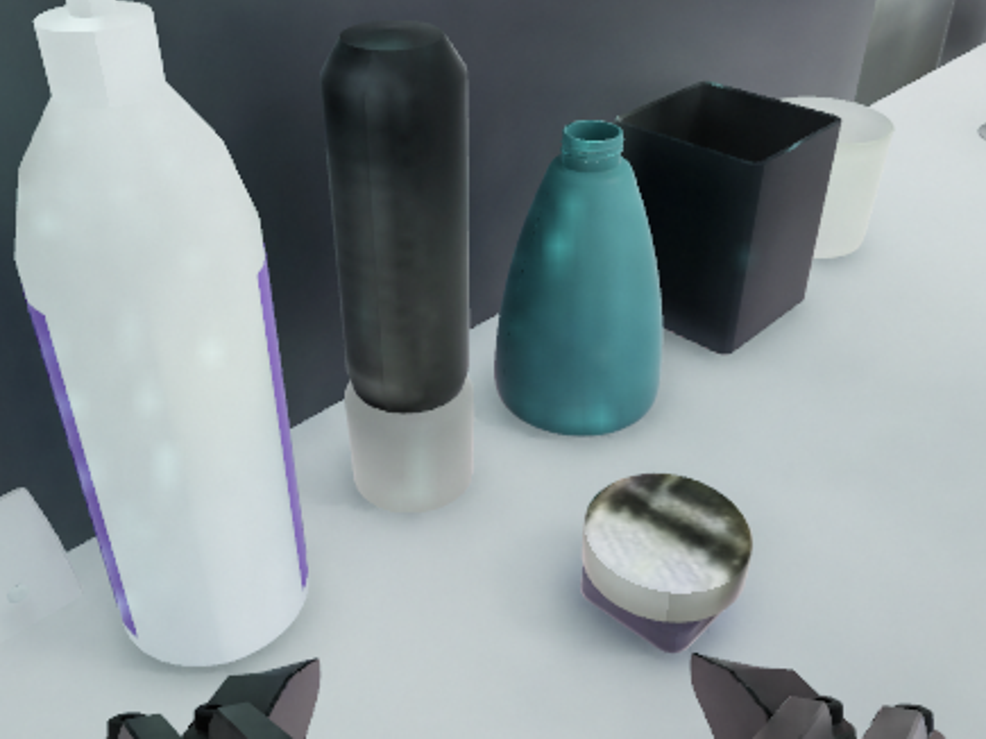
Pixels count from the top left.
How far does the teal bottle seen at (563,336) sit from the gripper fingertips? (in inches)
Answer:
8.7 inches
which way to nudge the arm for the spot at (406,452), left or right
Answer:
left
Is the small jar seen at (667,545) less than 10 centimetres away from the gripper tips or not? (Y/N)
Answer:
N
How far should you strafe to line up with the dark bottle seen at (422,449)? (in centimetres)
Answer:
left by 2.8 centimetres
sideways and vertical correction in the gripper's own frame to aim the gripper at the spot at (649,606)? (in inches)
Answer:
right by 2.2 inches; down by 0.5 inches
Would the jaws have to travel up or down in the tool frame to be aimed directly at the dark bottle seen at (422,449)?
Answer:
up
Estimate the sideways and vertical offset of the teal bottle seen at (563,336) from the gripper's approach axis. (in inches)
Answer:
right by 1.3 inches; up by 3.3 inches
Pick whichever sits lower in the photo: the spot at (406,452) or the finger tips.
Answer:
the finger tips
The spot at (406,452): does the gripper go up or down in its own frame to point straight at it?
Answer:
up
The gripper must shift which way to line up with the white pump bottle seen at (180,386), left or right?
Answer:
left
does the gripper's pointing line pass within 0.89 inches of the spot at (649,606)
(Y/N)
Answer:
N
